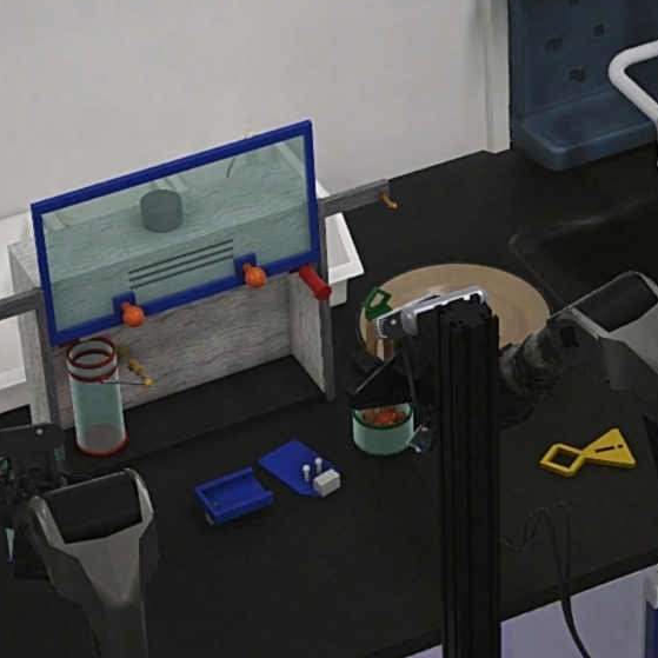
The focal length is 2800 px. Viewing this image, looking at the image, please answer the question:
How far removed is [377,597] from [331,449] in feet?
0.807

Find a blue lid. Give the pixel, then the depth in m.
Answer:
(220, 492), 2.993 m

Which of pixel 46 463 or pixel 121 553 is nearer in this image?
pixel 121 553

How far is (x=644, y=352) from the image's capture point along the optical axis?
101.62 inches

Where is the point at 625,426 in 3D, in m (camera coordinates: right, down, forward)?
(0.327, 0.108, 3.085)

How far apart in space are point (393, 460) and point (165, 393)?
281mm

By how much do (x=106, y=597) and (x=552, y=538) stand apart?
559 millimetres

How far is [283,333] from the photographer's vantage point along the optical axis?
318.0cm

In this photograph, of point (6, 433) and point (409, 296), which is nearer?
point (6, 433)

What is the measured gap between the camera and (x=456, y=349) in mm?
2257

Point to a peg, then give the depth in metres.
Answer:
(310, 276), 3.001 metres

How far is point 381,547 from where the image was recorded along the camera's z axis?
2.944 metres

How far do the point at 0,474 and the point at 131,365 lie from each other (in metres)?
0.318

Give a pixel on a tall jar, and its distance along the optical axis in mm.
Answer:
(98, 398), 3021 mm

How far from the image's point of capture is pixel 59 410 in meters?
3.093

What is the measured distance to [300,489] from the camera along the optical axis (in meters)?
3.019

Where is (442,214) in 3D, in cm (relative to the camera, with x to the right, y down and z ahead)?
(13.8, -14.0, 342.4)

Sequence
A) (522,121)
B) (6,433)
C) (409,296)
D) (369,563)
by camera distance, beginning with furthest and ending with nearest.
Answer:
1. (522,121)
2. (409,296)
3. (369,563)
4. (6,433)

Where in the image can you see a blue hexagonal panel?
(317, 471)

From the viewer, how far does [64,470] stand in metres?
2.817

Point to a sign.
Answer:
[609,444]

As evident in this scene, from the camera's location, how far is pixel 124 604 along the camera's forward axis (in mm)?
2357
